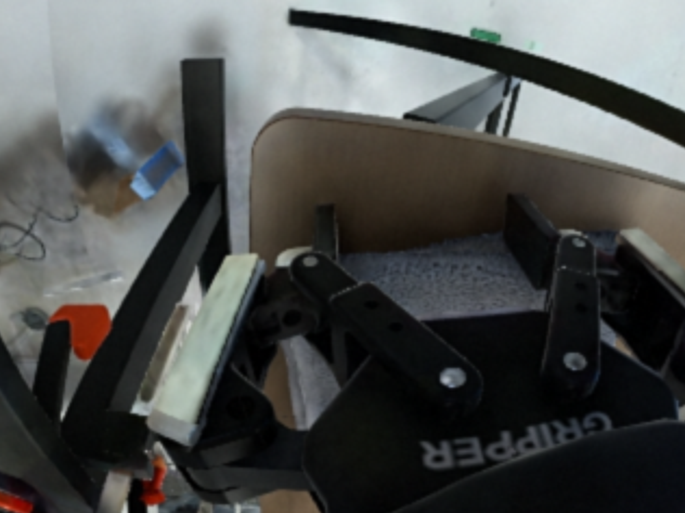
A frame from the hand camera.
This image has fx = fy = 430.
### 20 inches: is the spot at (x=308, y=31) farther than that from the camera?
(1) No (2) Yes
2

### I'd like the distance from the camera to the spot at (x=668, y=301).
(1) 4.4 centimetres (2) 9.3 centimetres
2

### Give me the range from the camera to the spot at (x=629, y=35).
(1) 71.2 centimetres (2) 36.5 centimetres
1

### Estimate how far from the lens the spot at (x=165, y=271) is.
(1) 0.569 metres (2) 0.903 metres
1

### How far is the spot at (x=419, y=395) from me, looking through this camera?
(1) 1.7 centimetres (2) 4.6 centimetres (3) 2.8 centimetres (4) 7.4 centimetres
4

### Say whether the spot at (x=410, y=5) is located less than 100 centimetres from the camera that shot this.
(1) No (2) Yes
2

